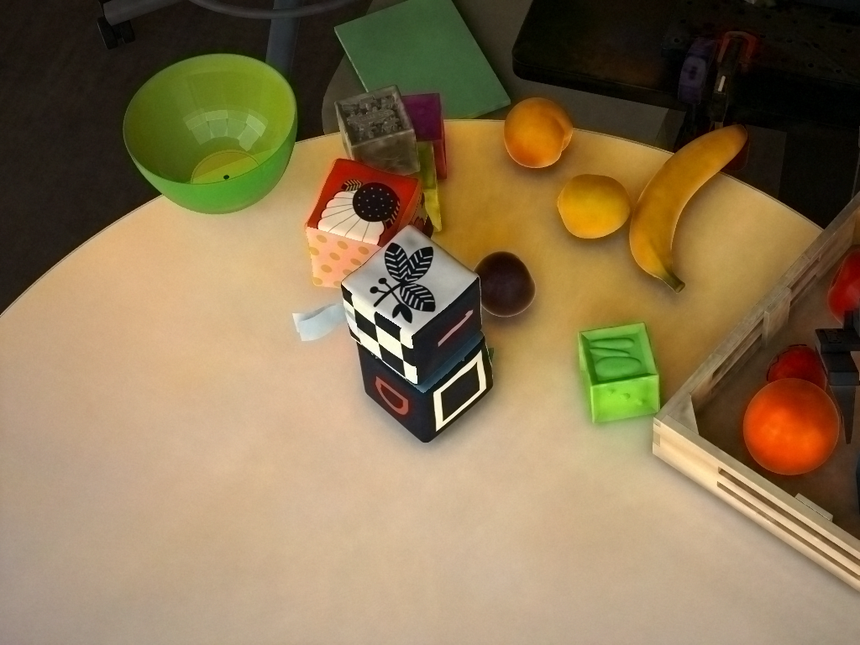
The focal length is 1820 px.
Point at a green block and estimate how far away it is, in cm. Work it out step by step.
Location: (627, 359)
Opposite edges: (611, 326), (627, 417)
Span in pixels = sqrt((627 - 611)^2 + (417 - 326)^2) = 92 px
Actual span: about 7.5 cm
Distance = focal length * actual span / span in pixels = 1820 * 7.5 / 92 = 148.4 cm
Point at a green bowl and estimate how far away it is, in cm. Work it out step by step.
Location: (213, 102)
Opposite edges: (122, 133), (296, 133)
Span in pixels = 296 - 122 = 174 px
Actual span: about 15.6 cm
Distance = focal length * actual span / span in pixels = 1820 * 15.6 / 174 = 163.2 cm
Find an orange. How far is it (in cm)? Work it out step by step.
Location: (809, 429)
Opposite edges: (791, 377), (791, 475)
Span in pixels = 475 - 377 = 98 px
Actual span: about 7.4 cm
Distance = focal length * actual span / span in pixels = 1820 * 7.4 / 98 = 137.4 cm
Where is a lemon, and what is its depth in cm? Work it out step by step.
Location: (610, 208)
Opposite edges: (562, 219), (625, 188)
Span in pixels = sqrt((625 - 562)^2 + (219 - 188)^2) = 70 px
Actual span: about 5.9 cm
Distance = focal length * actual span / span in pixels = 1820 * 5.9 / 70 = 153.4 cm
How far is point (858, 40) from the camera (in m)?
1.706
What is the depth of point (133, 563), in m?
1.433
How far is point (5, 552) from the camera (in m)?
1.449
